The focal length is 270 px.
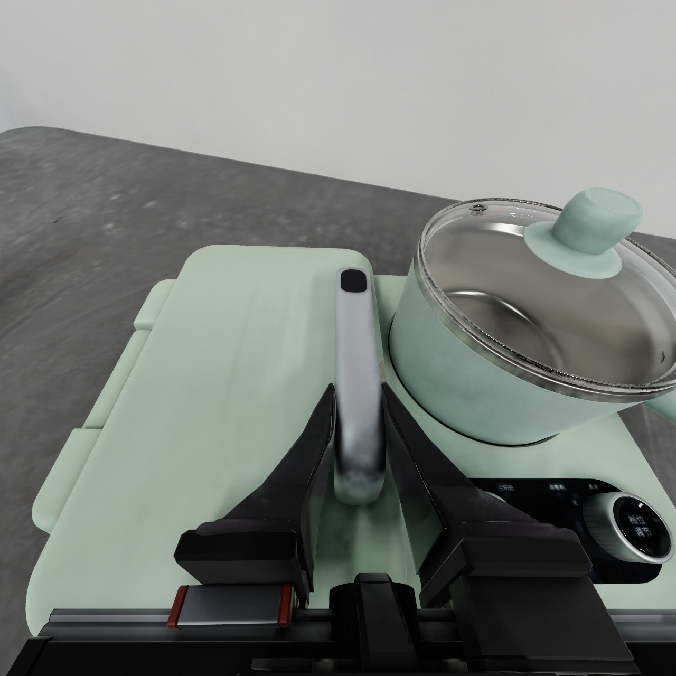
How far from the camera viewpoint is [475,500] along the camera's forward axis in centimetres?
7.8

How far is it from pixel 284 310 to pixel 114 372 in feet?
0.40

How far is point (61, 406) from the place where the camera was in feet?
0.79

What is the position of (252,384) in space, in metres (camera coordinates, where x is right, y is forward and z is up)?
(-0.052, 0.167, -0.028)

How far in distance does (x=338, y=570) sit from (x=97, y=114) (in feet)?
2.75

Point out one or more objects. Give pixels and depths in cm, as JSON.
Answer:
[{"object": "glass pot lid", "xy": [603, 285], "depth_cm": 13.3}, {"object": "small green pot", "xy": [493, 398], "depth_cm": 14.9}]

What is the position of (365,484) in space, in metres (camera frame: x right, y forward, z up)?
(0.012, 0.116, -0.062)

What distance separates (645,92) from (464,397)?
51.2cm

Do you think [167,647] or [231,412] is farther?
[231,412]

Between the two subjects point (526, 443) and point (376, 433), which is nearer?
point (376, 433)

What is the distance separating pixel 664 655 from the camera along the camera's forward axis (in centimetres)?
6.4

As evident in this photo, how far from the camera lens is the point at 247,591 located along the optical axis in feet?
0.23

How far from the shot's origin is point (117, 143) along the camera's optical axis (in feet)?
1.79

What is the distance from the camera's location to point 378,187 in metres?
0.51

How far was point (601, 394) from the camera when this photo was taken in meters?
0.12

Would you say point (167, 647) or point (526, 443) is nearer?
point (167, 647)

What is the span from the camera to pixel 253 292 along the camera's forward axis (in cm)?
21.1

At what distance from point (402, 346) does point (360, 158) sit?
43.9cm
